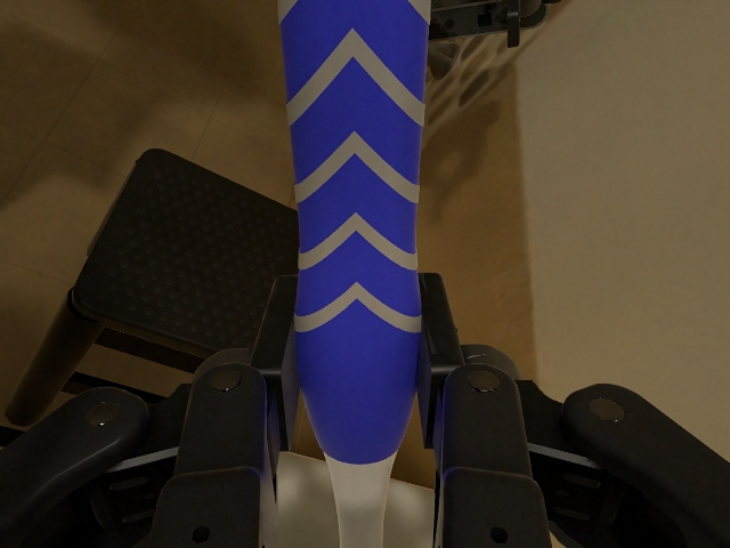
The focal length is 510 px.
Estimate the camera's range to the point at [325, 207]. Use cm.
8.8 cm

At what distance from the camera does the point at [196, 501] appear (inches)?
2.4 in

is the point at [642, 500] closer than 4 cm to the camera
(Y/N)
N

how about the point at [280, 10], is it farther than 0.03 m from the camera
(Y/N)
Y

